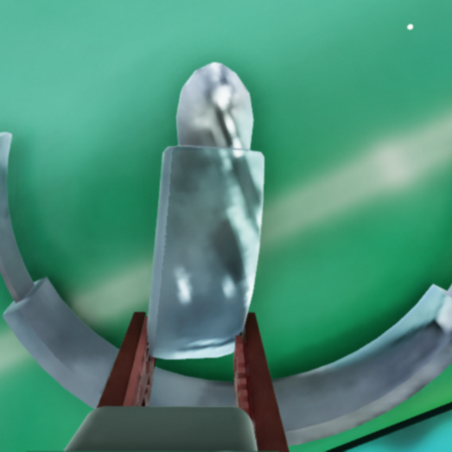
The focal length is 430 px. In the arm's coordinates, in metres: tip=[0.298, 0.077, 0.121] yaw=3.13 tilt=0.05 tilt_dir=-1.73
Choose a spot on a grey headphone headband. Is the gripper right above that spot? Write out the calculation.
Grey headphone headband: at (447, 314)
Spot straight below the gripper: (196, 304)
Gap right in the picture ≈ 0.087 m
Gap up in the picture ≈ 0.007 m (as if seen from straight overhead; perspective puts the point's pixel below the landing spot)
Picture right, in the arm's axes = (cos(yaw), sin(yaw)) = (cos(3.13), sin(3.13)) = (-1.000, 0.012)
Picture up, in the arm's axes = (-sin(yaw), cos(yaw)) = (-0.012, -1.000)
Move = gap right · picture right + gap up · picture up = 0.087 · (-1.000, 0.012) + 0.007 · (-0.012, -1.000) = (-0.087, -0.006) m
Goal = tip + move = (0.298, 0.077) + (-0.087, -0.006) = (0.211, 0.071) m
Distance to move = √((-0.087)² + (-0.006)²) = 0.087 m
Lined up (within 0.02 m)? 0.087 ≥ 0.02, so no
